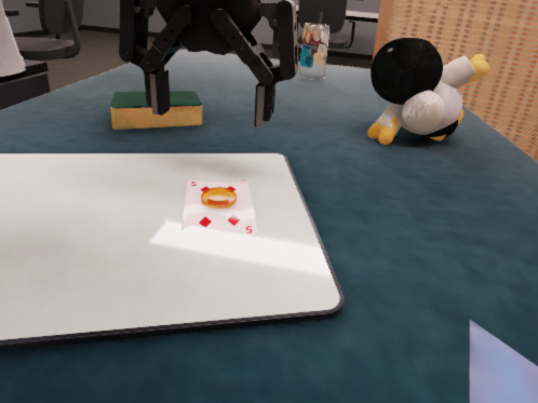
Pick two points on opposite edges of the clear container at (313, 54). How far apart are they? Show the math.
Actual size: about 11.7 cm
Endpoints: (311, 80), (317, 23)
Size in the image = sqrt((317 - 311)^2 + (80 - 23)^2) = 57 px
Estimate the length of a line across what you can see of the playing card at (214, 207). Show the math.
Actual size: about 5.7 cm
Endpoints: (183, 207), (253, 207)
Size in the image = 253 - 183 = 70 px
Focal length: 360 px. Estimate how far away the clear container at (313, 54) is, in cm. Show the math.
Distance = focal length * actual size / size in the image = 360 * 11.7 / 57 = 73.9 cm
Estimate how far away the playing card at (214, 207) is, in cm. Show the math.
Distance = focal length * actual size / size in the image = 360 * 5.7 / 70 = 29.3 cm
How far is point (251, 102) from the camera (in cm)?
60.8
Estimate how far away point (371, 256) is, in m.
0.272
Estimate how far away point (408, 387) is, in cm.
18.2
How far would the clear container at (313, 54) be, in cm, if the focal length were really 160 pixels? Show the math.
Distance = focal length * actual size / size in the image = 160 * 11.7 / 57 = 32.8 cm
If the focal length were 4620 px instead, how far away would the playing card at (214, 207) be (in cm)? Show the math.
Distance = focal length * actual size / size in the image = 4620 * 5.7 / 70 = 376.2 cm
